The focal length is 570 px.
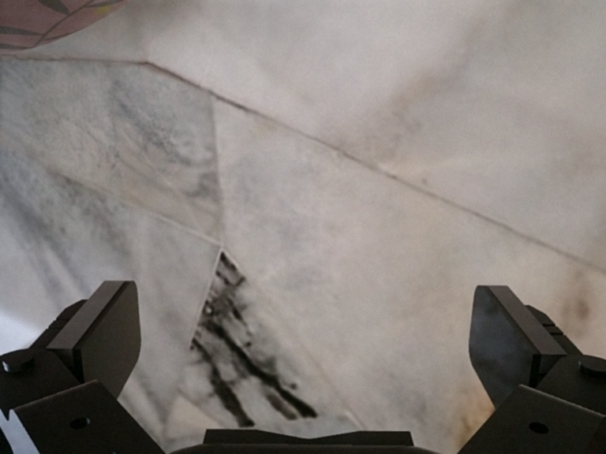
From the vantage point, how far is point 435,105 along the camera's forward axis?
0.491 metres

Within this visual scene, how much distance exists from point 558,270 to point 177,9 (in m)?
0.419

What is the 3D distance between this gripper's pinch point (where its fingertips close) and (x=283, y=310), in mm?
457

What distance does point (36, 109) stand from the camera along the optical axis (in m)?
0.601

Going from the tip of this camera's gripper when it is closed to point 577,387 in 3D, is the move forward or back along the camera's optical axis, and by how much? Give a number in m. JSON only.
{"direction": "back", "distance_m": 0.056}

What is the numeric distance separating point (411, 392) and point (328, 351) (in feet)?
0.313

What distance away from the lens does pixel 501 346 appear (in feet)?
0.408

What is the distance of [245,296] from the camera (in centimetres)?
61.0

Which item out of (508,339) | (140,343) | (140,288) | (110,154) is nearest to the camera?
(508,339)

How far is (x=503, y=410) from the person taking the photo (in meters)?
0.080

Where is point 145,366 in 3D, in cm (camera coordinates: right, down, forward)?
(-18.8, 16.7, 68.1)

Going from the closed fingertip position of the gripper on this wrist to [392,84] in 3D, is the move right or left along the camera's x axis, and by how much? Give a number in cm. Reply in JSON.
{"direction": "right", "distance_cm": 7.7}

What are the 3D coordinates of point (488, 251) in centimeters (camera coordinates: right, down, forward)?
(17.0, 2.2, 52.2)

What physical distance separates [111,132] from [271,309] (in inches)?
9.76

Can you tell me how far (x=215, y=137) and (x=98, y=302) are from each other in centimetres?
44.4

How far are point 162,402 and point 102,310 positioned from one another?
61.7cm

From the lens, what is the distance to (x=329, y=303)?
0.585 m

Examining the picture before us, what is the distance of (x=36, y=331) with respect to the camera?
71.1 cm

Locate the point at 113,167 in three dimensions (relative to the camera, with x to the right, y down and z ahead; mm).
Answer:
(-200, -63, 600)

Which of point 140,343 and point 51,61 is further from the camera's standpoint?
point 51,61

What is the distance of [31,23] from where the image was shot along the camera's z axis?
1.382ft

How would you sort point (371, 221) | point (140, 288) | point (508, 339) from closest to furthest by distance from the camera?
point (508, 339) < point (371, 221) < point (140, 288)

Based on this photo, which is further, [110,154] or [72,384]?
[110,154]

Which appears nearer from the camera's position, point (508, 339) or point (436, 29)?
point (508, 339)

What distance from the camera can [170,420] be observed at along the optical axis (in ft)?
2.297

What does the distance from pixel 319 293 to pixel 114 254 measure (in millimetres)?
237

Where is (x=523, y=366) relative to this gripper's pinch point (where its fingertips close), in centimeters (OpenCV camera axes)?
(4.3, 0.6, -4.0)
